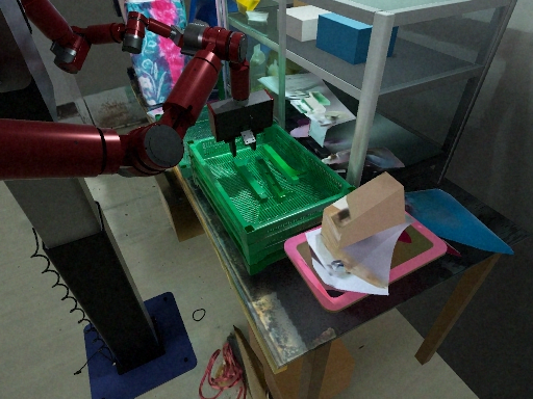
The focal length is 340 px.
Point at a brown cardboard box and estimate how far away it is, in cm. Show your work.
Position in the image: (379, 195)
Opposite edges: (324, 237), (403, 192)
Size in the image = √((403 − 324)² + (237 − 192)²) = 91 px
True size ≈ 19.6 cm
Depth = focal length × true size ÷ size in the image = 340 × 19.6 ÷ 91 = 73.2 cm
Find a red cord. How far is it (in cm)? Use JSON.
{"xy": [227, 362], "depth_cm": 144.3}
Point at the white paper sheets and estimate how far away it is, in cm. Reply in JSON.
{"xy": [365, 275], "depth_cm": 65.7}
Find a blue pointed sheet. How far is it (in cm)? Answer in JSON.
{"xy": [440, 208], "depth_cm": 85.8}
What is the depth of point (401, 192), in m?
0.727
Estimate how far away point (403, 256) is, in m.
0.844
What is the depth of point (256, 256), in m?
0.766
